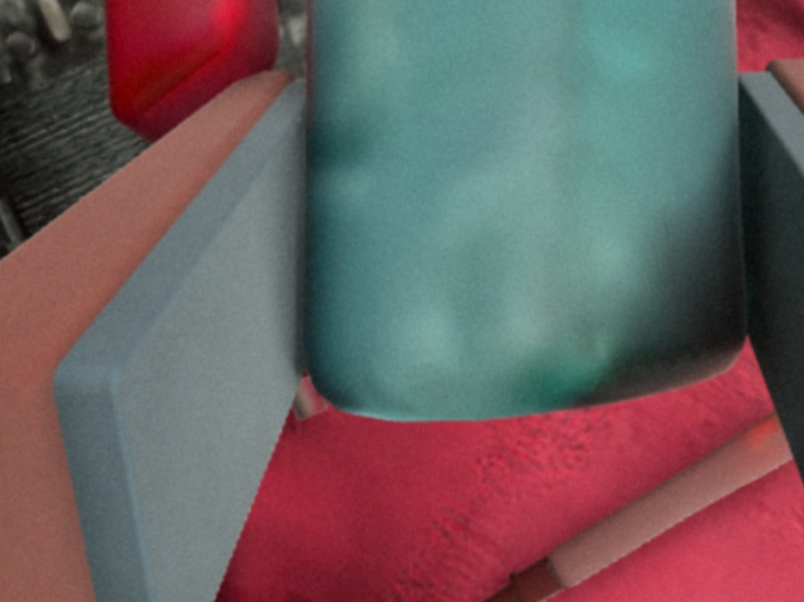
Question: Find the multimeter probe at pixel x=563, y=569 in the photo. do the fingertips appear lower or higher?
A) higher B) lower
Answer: A

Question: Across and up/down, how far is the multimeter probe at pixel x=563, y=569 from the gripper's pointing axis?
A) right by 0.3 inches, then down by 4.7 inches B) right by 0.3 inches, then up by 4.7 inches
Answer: A

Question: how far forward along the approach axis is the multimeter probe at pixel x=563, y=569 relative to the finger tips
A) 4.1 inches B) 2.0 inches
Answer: A

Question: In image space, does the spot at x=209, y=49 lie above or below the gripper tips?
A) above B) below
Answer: A

